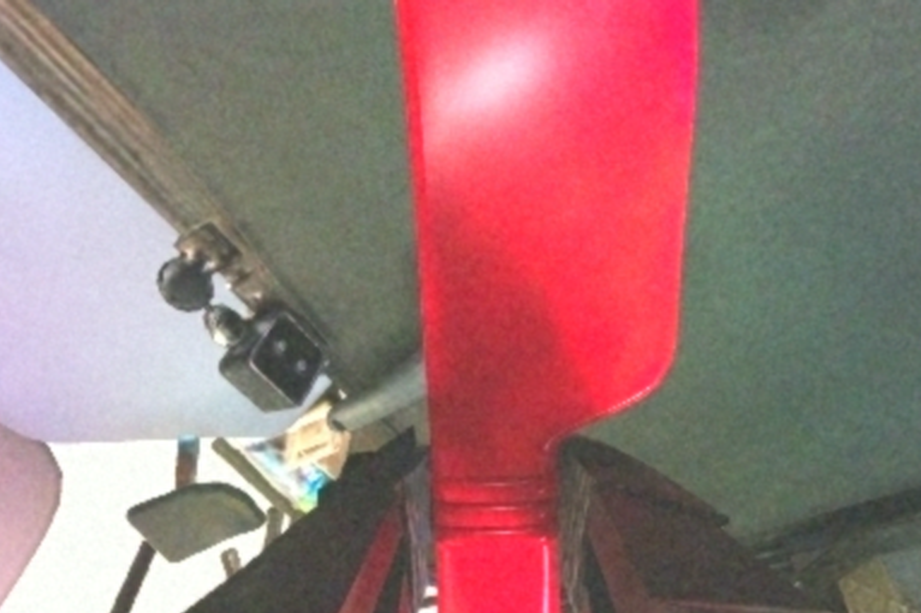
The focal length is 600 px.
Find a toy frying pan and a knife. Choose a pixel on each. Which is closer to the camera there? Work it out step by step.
Toy frying pan: at (385, 390), depth ≈ 36.7 cm
Knife: at (539, 222), depth ≈ 8.8 cm
Depths: 8.8 < 36.7
Closer to the camera: knife
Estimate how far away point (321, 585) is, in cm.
6.4
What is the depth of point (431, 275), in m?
0.090
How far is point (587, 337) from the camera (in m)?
0.094
